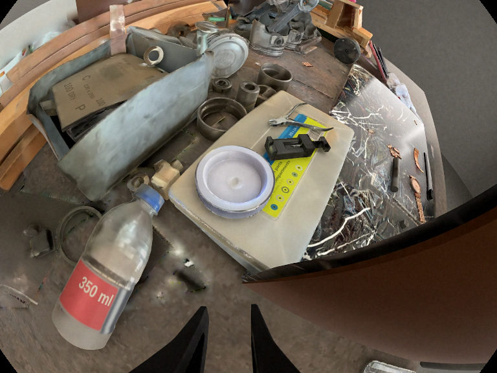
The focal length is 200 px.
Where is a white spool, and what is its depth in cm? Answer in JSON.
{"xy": [250, 187], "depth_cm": 20.2}
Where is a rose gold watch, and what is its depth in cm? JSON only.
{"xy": [413, 183], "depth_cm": 35.4}
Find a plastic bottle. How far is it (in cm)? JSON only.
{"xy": [83, 320], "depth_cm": 10.4}
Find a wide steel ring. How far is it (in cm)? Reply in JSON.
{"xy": [213, 107], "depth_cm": 30.5}
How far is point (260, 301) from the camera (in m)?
0.204
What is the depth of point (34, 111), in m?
0.160
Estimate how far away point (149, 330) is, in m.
0.161
